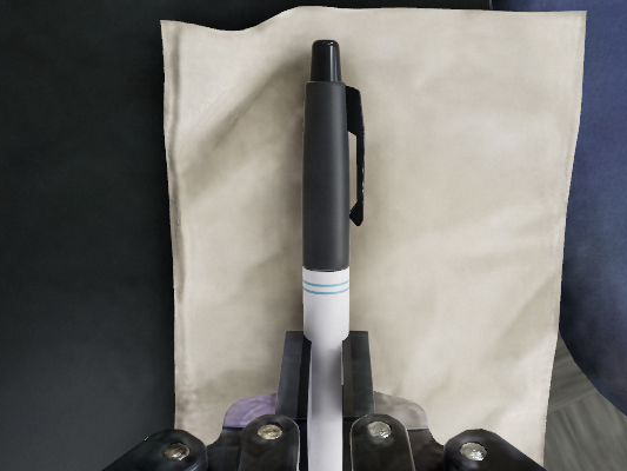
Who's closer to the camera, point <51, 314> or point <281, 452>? Point <281, 452>.
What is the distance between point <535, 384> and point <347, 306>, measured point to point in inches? Roughly 2.4 inches.
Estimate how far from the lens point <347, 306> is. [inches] Roughly 6.7 inches.
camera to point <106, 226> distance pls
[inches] Roughly 7.2 inches.
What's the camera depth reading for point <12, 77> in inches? Roughly 6.8 inches.
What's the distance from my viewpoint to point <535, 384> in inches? Roughly 7.3 inches.
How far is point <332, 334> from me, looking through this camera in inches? Roughly 6.6 inches.
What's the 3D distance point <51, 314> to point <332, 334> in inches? Roughly 3.3 inches.
